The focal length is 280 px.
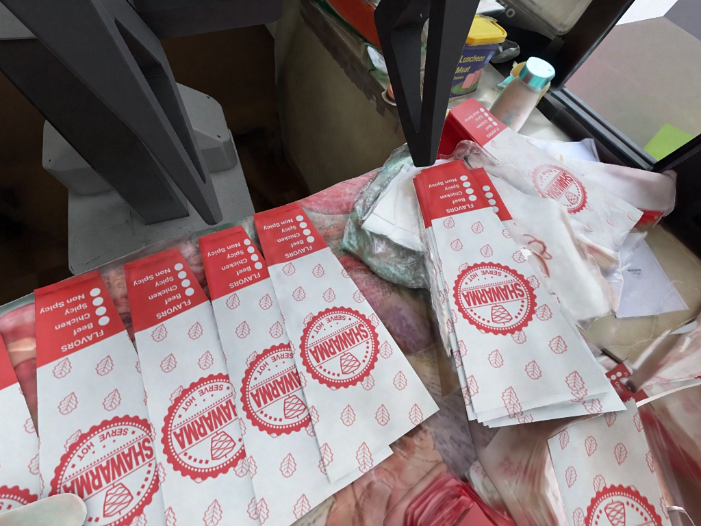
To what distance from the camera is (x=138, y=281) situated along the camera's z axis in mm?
278

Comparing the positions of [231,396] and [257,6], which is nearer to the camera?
[257,6]

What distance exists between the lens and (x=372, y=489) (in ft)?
0.773

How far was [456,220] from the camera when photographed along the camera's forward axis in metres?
0.324

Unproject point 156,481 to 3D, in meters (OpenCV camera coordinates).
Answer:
(-0.148, 0.167, 0.214)

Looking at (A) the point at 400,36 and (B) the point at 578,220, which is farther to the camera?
(B) the point at 578,220

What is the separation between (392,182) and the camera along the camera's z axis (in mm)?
366

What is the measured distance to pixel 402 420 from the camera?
253 millimetres

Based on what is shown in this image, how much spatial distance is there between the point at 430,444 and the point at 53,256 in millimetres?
1351

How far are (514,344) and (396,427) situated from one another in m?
0.131

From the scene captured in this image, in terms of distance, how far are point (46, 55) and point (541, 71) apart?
0.735 metres

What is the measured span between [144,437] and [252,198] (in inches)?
43.04

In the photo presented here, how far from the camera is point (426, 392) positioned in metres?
0.268

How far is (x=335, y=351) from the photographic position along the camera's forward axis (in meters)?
0.270

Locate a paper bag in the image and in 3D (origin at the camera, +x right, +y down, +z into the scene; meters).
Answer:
[237, 267], at (-0.117, 0.005, 0.291)

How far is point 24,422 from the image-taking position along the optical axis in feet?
0.721

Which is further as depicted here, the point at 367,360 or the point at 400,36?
the point at 367,360

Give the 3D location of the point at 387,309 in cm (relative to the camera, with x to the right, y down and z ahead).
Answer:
(4.0, 5.1, 30.3)
